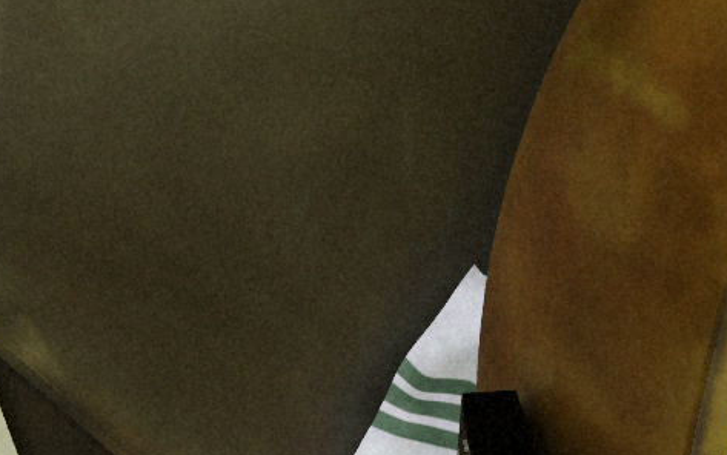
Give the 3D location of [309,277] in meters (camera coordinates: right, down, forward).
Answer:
(-0.021, 0.020, 0.504)

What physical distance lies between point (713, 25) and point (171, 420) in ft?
1.304

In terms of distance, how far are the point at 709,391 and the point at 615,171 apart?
0.103 ft

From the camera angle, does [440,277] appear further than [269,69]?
Yes

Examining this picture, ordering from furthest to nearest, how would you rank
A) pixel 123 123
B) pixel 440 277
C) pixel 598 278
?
1. pixel 440 277
2. pixel 123 123
3. pixel 598 278

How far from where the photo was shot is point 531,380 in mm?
166

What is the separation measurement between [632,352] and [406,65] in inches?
14.14

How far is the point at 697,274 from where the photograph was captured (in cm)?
13.4

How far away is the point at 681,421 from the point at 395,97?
0.369 m

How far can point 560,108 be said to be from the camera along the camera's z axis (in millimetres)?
176

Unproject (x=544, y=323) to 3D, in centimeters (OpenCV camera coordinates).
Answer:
(2.3, 1.2, 16.3)

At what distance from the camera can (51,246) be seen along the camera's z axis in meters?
0.476

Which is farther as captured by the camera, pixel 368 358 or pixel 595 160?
pixel 368 358

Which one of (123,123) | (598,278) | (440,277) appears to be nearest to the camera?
(598,278)

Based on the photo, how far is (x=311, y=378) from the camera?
1.704 ft

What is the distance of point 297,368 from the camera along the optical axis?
0.516 metres

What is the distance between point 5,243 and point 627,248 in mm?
362

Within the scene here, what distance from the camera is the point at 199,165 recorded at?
1.569 ft

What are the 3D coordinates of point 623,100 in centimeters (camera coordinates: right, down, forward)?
(3.2, -1.5, 15.6)

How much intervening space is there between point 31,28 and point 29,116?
3.1 cm

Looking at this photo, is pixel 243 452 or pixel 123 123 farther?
pixel 243 452

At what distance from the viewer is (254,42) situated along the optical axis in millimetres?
471

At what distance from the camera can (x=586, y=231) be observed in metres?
0.156
